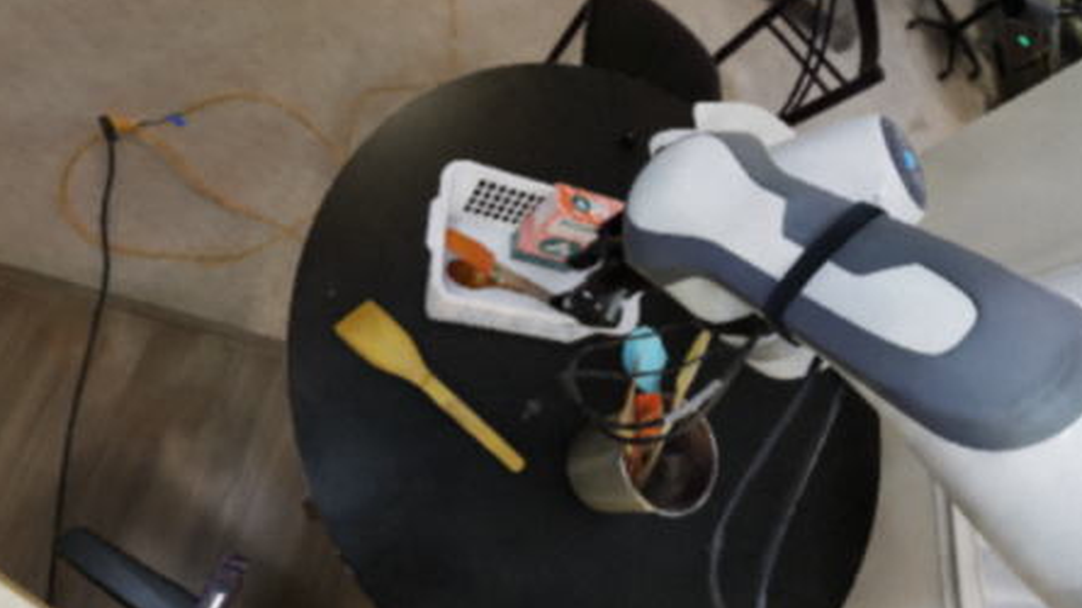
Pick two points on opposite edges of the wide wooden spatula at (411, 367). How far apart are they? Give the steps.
Real size ≈ 29.4 cm
Endpoints: (350, 314), (525, 464)
Size in the image = √((525 − 350)² + (464 − 314)²) = 230 px
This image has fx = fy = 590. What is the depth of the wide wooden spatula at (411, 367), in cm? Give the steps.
Distance from the camera = focal length × real size ÷ size in the image = 590 × 29.4 ÷ 230 = 75.4 cm
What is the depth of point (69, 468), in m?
1.150
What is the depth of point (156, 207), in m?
1.343
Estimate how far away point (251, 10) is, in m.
1.579
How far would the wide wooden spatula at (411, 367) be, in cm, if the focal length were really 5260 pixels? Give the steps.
Distance from the camera = focal length × real size ÷ size in the image = 5260 × 29.4 ÷ 230 = 672.4 cm
